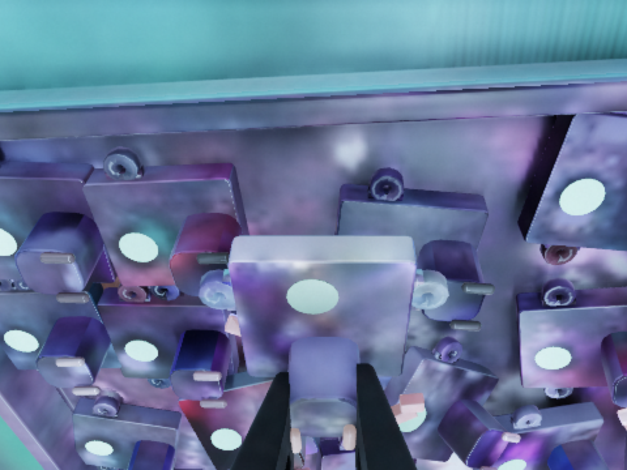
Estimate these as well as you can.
**Which one is closer up, the module at <366, 300> or the spot at <399, 417>?**
the module at <366, 300>

**Which has the larger distance to the camera, the spot at <45, 278> or the spot at <319, 349>?**
the spot at <45, 278>

**How far into the scene is the spot at <532, 421>, counting from the camera?**
17.6 cm

**What is the distance between the camera and the spot at <583, 153>?**
12.2 cm

**Of the two, the spot at <256, 345> and the spot at <136, 346>, which is closest to the camera?**
the spot at <256, 345>

